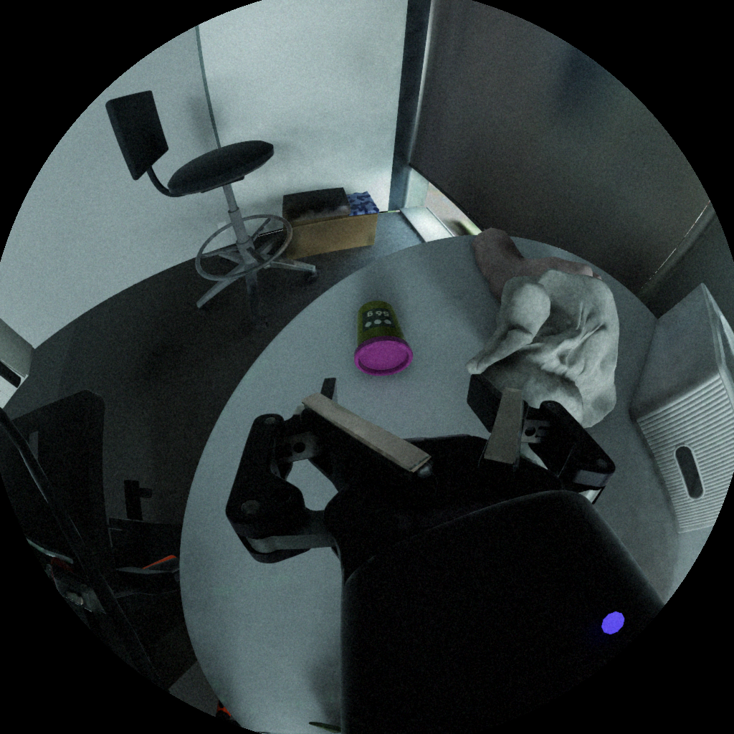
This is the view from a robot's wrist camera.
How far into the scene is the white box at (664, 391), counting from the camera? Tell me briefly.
The white box at (664, 391) appears at a camera distance of 175 mm.
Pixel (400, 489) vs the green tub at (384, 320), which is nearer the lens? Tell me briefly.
Weighing pixel (400, 489) against the green tub at (384, 320) for camera distance, the nearer is pixel (400, 489).
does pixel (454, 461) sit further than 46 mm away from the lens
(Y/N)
Y
